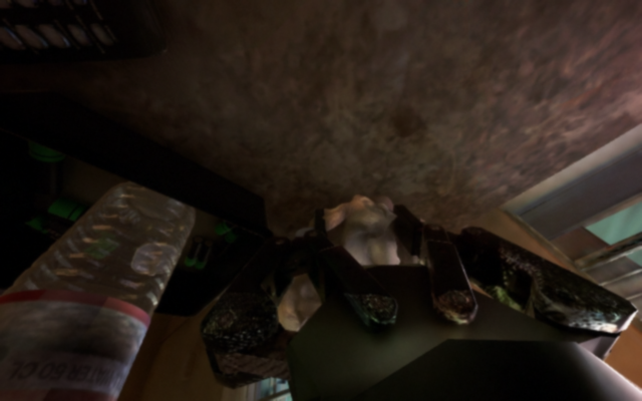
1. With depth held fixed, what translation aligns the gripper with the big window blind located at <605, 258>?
Move the gripper 0.315 meters right and 0.084 meters down.
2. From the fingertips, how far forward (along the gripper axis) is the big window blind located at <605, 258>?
About 0.051 meters, forward only.
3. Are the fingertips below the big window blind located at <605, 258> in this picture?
No.
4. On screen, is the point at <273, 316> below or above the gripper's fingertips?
In the picture, the point at <273, 316> is below the gripper's fingertips.
